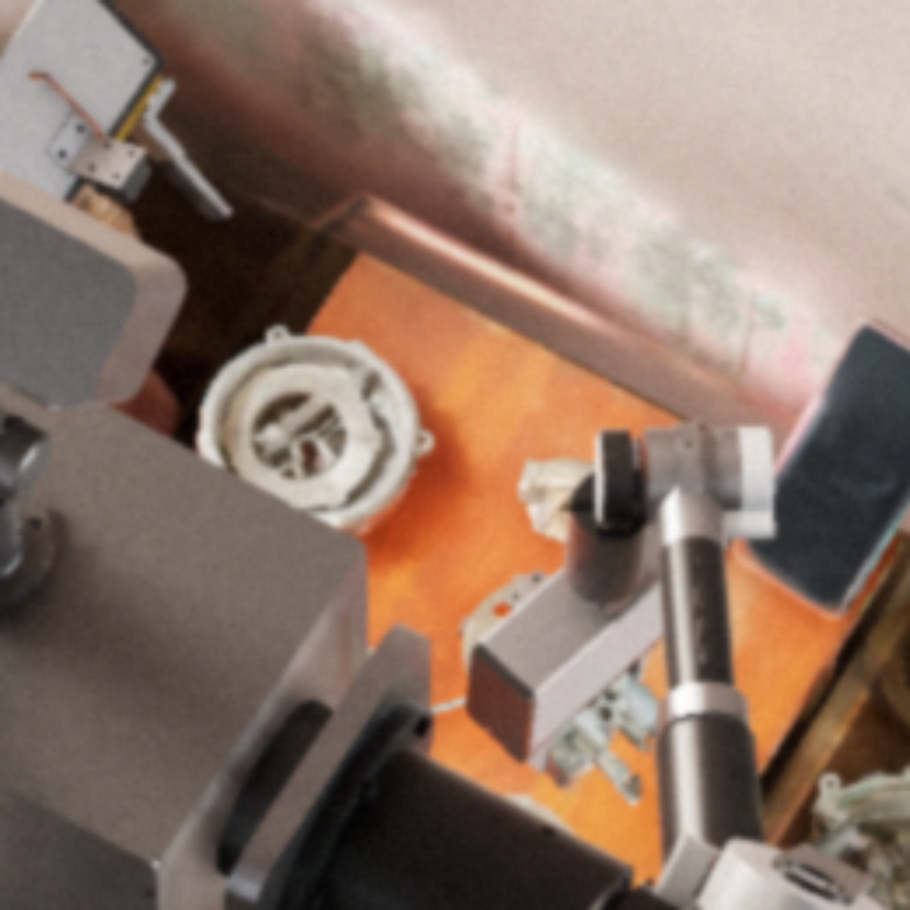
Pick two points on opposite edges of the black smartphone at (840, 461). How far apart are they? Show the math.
True size ≈ 7.8 cm
Edges: (792, 434), (909, 501)
Apparent size = √((909 − 792)² + (501 − 434)²) = 135 px
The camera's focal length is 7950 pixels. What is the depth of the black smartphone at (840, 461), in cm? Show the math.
Distance = focal length × true size / apparent size = 7950 × 7.8 / 135 = 459.3 cm
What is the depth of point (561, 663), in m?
4.24
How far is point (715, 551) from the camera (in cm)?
410.6
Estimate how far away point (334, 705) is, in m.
3.63
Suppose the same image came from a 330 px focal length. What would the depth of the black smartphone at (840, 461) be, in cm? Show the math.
Distance = focal length × true size / apparent size = 330 × 7.8 / 135 = 19.1 cm
